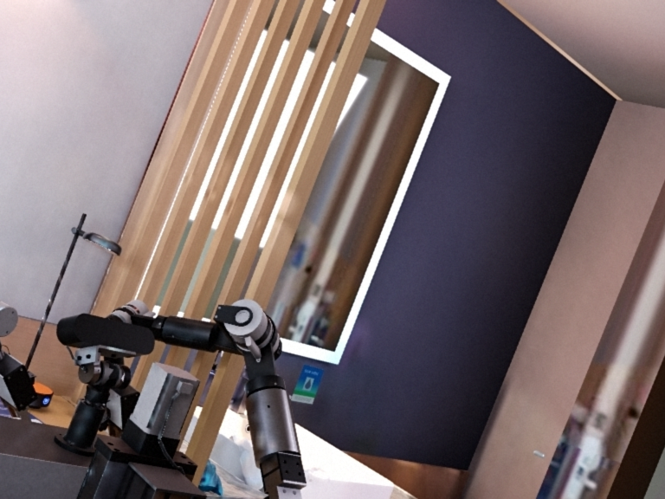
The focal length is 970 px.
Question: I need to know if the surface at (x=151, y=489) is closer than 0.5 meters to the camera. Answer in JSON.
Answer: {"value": false}

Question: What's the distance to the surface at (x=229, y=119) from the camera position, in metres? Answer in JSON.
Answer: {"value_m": 2.61}

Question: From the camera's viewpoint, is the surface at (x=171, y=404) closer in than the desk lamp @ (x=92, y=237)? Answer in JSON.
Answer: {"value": true}

